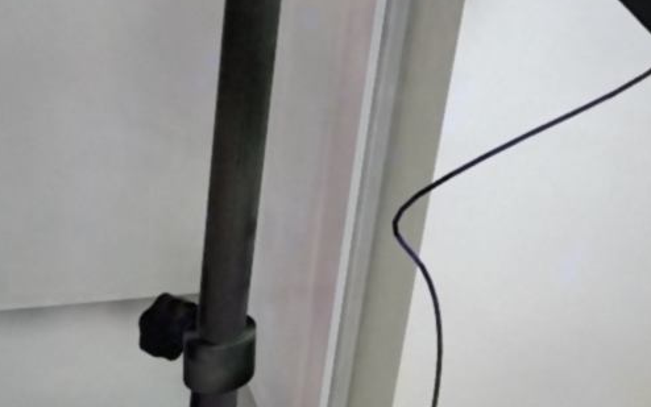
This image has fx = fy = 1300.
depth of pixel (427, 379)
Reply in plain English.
Somewhere near 1.74 m.
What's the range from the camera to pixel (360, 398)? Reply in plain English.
Estimated at 1.86 m.
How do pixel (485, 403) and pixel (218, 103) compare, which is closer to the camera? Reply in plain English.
Pixel (218, 103) is closer to the camera.
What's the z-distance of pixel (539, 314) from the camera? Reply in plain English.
The depth is 1.75 m.
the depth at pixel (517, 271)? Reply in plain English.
Somewhere near 1.69 m.
